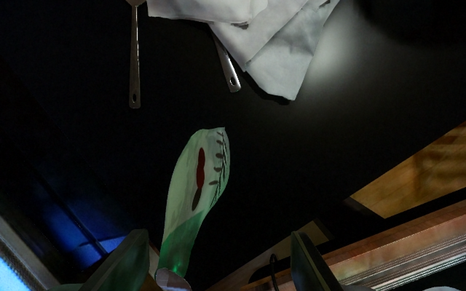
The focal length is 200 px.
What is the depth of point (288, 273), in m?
0.41
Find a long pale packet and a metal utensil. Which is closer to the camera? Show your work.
Long pale packet: pixel (196, 166), depth ≈ 18.9 cm
Metal utensil: pixel (229, 66), depth ≈ 32.6 cm
Compare the depths: 18.9 < 32.6
Answer: long pale packet
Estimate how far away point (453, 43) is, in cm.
32.9
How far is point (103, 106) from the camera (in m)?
0.34
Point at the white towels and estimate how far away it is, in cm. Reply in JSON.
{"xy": [266, 51], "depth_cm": 31.5}
